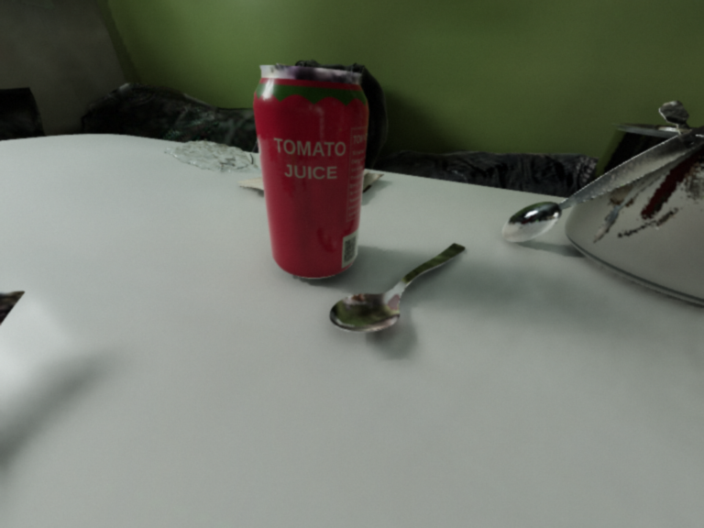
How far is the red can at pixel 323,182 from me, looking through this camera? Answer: I'd say 14.5cm.
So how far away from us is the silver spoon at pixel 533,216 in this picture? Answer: 23.2cm from the camera.
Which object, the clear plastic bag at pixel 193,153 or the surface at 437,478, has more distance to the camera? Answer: I'd go with the clear plastic bag at pixel 193,153.
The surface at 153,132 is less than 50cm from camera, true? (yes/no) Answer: no
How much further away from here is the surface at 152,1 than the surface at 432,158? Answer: About 21.9cm further away.
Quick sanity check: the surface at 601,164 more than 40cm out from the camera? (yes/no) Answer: no
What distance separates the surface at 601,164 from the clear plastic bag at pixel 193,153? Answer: Just about 52.5cm.
